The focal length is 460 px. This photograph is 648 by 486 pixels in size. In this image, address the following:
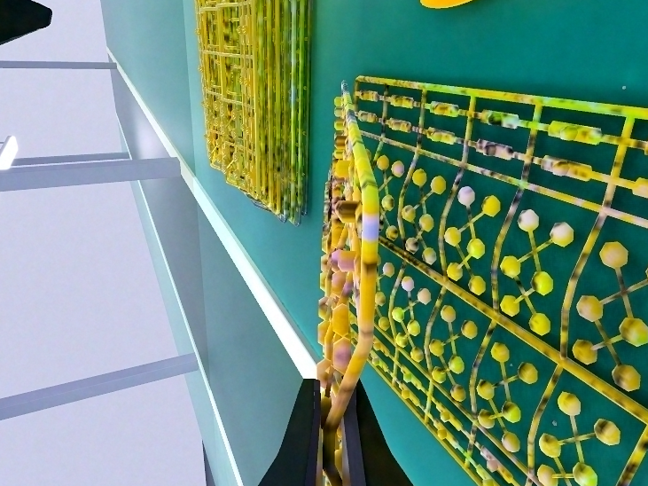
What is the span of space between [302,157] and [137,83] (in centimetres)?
168.2

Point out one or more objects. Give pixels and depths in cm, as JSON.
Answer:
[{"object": "plastic runner", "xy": [627, 403], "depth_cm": 16.3}]

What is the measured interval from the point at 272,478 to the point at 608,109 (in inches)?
6.05

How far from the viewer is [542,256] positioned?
193 mm

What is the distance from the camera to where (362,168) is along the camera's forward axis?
103 mm

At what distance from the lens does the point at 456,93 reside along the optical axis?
21.9 cm

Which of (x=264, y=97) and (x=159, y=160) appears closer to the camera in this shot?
(x=264, y=97)

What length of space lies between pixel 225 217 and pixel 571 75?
0.617 meters

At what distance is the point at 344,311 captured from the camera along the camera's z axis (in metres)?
0.128

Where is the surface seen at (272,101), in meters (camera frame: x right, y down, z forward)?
(-0.042, -0.114, 0.369)

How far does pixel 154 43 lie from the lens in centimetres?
119.5

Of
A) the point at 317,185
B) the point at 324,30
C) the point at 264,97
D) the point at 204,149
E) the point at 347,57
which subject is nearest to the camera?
the point at 347,57

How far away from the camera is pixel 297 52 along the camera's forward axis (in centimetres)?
36.2

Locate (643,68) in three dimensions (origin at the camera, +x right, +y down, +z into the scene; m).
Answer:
(0.103, -0.056, 0.147)

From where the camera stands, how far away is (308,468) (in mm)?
95

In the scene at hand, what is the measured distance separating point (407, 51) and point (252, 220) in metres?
0.374

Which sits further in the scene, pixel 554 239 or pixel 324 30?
pixel 324 30

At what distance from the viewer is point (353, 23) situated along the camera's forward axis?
30.2 centimetres
